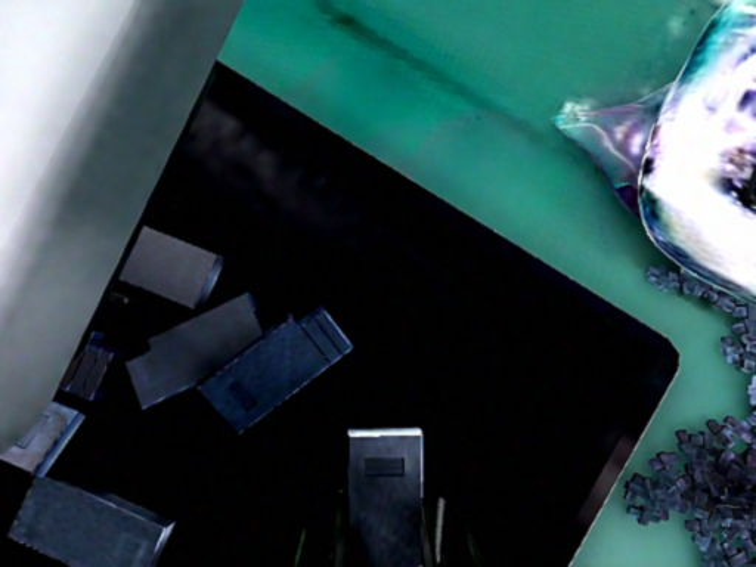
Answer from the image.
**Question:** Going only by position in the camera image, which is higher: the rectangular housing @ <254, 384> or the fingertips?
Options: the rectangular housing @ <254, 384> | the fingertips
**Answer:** the rectangular housing @ <254, 384>

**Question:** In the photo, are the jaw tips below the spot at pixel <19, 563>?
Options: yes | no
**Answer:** no

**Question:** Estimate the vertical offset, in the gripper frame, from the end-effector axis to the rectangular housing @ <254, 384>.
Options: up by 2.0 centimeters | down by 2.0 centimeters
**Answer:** up by 2.0 centimeters

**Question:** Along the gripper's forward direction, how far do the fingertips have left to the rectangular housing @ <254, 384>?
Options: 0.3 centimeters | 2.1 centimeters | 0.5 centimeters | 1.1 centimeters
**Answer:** 2.1 centimeters

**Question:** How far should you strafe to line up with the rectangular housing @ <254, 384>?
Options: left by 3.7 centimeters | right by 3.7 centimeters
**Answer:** left by 3.7 centimeters

